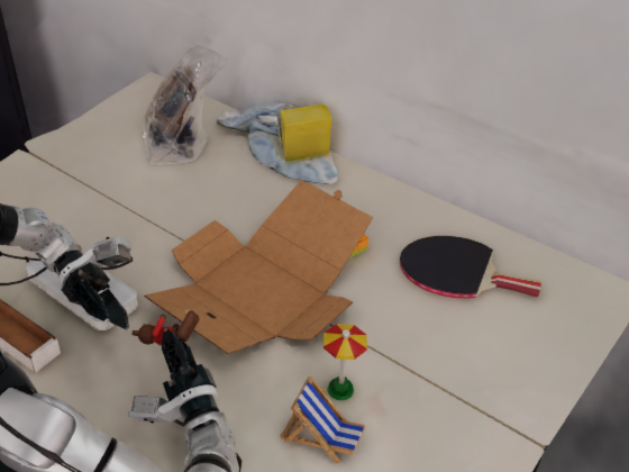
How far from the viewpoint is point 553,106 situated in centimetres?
134.0

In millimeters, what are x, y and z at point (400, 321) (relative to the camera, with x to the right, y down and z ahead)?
(146, 146, 1338)

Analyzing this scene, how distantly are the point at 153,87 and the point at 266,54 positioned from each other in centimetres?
35.5

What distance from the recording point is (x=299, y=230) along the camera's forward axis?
1.447 m

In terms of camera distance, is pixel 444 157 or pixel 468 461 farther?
pixel 444 157

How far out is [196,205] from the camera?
155.4 cm

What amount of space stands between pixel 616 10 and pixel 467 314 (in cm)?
53.6

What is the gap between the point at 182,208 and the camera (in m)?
1.544

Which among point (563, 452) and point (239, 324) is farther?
point (563, 452)

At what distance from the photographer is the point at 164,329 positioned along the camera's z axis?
1117 millimetres

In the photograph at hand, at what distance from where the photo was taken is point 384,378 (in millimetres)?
1246

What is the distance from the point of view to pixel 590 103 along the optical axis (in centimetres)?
129.8

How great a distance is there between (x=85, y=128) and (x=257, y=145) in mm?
392

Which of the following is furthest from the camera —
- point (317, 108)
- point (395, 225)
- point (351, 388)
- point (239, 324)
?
point (317, 108)

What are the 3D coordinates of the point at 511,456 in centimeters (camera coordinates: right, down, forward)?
(28.7, 32.2, 114.6)

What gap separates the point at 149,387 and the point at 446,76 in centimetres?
75.4

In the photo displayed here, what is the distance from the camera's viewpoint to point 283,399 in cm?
120.6
